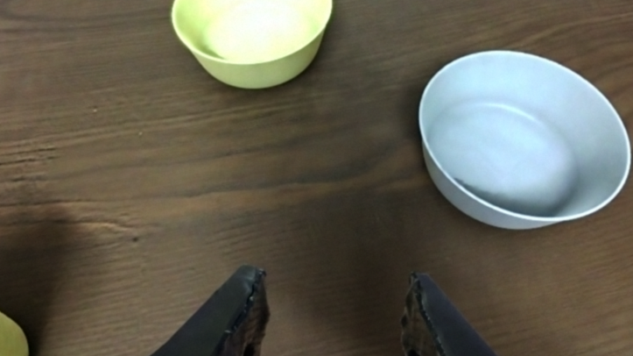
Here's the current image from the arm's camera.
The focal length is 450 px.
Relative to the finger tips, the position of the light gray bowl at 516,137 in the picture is higher.
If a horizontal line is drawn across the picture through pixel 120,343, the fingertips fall above it.
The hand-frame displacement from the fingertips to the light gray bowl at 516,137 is 12.8 centimetres right, 6.6 centimetres down and 21.5 centimetres forward.
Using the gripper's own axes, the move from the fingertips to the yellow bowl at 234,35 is 8.6 centimetres left, 1.6 centimetres down and 29.6 centimetres forward.
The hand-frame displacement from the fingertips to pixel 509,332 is 10.0 centimetres right, 13.5 centimetres down and 11.0 centimetres forward.
